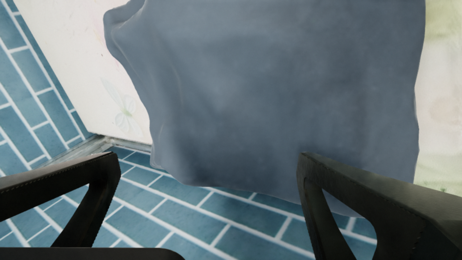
Before approaching the point at (245, 171), the arm must first move 2.3 cm right and 5.9 cm down.
Before approaching the point at (254, 243), the arm must first move 3.7 cm right and 16.7 cm down.
Measured sideways from the fingers, the position of the point at (169, 142) is 4.9 cm left.
Projected onto the approach axis, the distance from the fingertips to the point at (245, 171) comes to 7.9 cm.
In the pointing direction, the distance still to close between the jaws and the point at (254, 243) is 9.8 cm.
